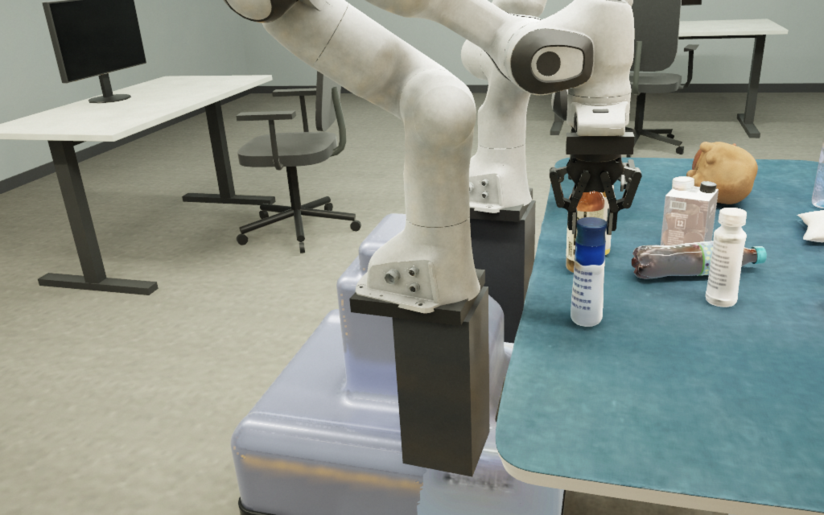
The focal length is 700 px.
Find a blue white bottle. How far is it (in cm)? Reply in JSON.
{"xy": [594, 262], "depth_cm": 108.9}
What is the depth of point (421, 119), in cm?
101.2
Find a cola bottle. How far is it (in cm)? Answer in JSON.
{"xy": [644, 261], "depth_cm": 126.0}
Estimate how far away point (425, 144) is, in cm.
104.5
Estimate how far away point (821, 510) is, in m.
0.75
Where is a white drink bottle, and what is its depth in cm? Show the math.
Position in the image: (727, 273)
Endpoints: (720, 306), (731, 226)
Size in pixels = sqrt((731 - 720)^2 + (306 - 226)^2) = 81 px
Real size: about 13.9 cm
Depth = focal length * real size / size in pixels = 700 * 13.9 / 81 = 120.1 cm
